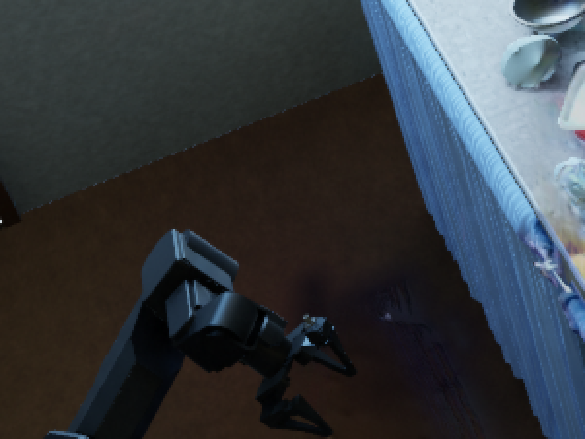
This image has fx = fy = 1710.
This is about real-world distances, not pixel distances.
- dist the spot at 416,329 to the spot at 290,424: 1.84 m.
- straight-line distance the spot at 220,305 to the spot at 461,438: 1.64 m.
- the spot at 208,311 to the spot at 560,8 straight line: 1.21 m.
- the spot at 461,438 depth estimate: 3.66 m.
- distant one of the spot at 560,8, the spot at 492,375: The spot at 492,375.
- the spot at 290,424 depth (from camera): 2.14 m.
